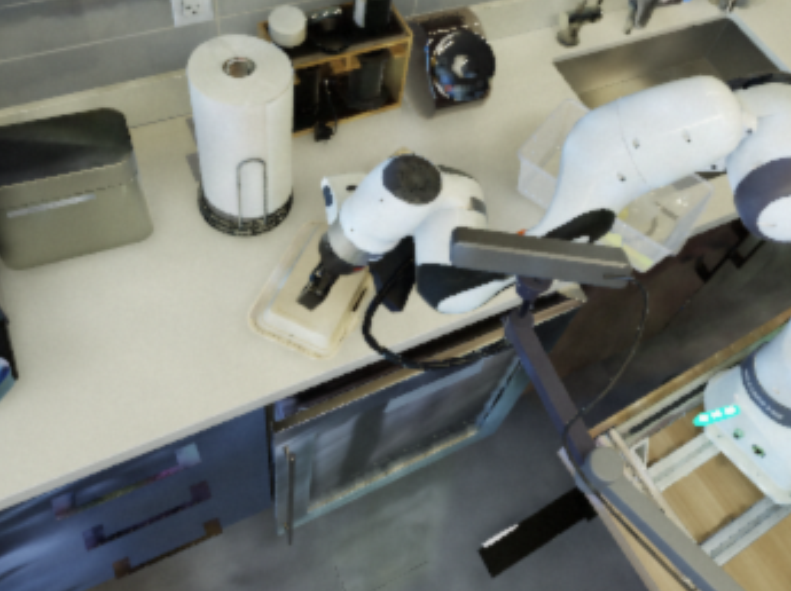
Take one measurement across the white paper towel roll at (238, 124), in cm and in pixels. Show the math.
True span: about 14.1 cm
Edges: (195, 124), (291, 124)
Span in the image = 291 - 195 = 96 px
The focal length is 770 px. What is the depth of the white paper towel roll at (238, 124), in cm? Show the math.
Distance from the camera = focal length * true span / span in the image = 770 * 14.1 / 96 = 113.1 cm
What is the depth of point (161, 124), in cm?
144.5
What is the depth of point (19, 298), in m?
1.206
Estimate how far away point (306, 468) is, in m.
1.435
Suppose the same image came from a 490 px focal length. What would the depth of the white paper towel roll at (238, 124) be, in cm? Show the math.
Distance from the camera = focal length * true span / span in the image = 490 * 14.1 / 96 = 72.0 cm
